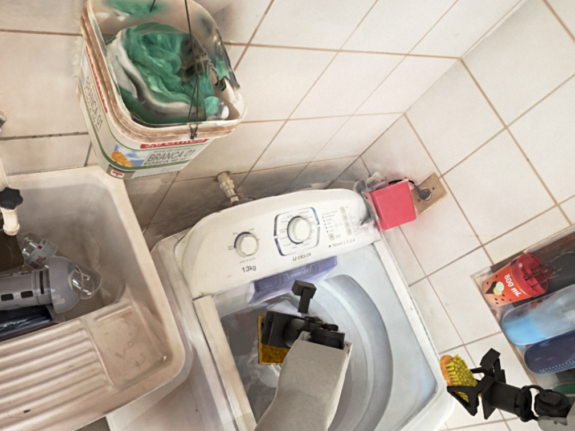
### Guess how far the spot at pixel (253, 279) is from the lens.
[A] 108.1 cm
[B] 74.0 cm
[A]

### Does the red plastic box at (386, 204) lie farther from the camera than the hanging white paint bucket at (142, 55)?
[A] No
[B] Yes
[B]

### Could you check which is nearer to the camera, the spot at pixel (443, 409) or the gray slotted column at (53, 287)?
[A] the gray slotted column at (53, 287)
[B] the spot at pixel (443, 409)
[A]

